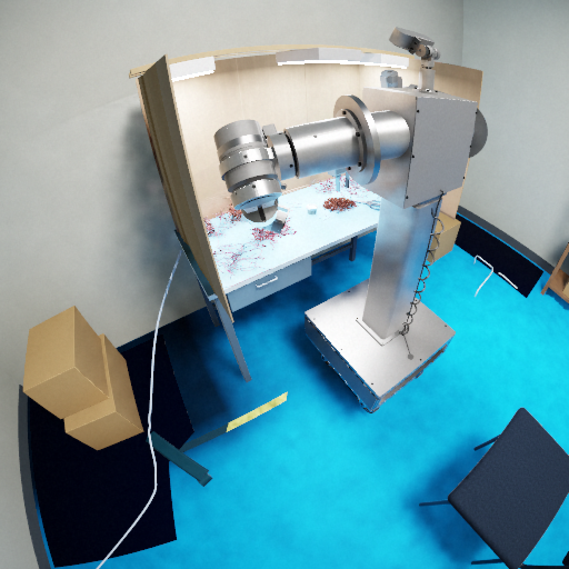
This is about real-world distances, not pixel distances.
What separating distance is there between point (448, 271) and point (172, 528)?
8.207ft

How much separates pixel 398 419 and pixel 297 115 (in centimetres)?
165.2

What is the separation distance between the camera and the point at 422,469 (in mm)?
1074

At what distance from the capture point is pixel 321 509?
3.299ft

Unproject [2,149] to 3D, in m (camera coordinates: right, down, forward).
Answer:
(-1.277, -0.612, 0.736)

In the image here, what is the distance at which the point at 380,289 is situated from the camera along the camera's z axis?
1.034 metres

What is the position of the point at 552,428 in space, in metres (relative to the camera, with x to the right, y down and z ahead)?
(1.610, 0.863, 1.014)

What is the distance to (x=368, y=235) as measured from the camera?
8.087ft

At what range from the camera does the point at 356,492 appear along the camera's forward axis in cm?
104.7

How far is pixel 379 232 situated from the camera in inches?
35.91

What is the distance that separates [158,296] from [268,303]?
0.741 m

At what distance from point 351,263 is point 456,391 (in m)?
1.231

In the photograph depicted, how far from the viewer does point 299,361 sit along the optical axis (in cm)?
160.8

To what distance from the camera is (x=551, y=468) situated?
58.4 centimetres

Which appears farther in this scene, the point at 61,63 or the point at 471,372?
the point at 471,372

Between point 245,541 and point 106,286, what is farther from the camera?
point 106,286

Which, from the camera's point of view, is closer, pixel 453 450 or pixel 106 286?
pixel 453 450

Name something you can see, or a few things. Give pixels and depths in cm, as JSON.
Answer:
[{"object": "table drawer", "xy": [293, 275], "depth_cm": 118.4}]
